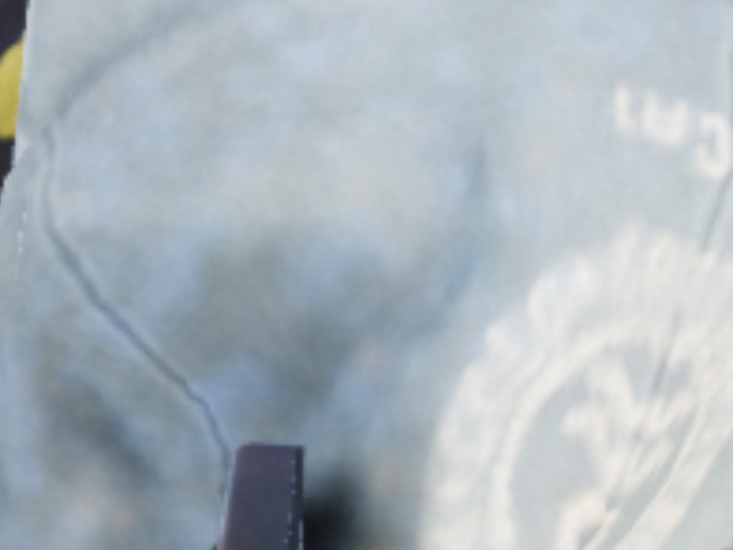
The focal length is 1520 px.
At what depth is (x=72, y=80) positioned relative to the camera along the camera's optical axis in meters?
0.197

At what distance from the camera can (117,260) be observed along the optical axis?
176 millimetres

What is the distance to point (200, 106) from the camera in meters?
0.177

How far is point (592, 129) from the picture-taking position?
0.165 metres

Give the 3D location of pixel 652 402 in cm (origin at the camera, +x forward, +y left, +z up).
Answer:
(16.0, -3.0, -1.3)

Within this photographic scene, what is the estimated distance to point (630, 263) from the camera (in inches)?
6.32

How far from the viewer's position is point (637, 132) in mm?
165

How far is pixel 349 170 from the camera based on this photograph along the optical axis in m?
0.167

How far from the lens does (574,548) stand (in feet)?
0.517

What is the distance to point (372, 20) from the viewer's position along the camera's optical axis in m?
0.177
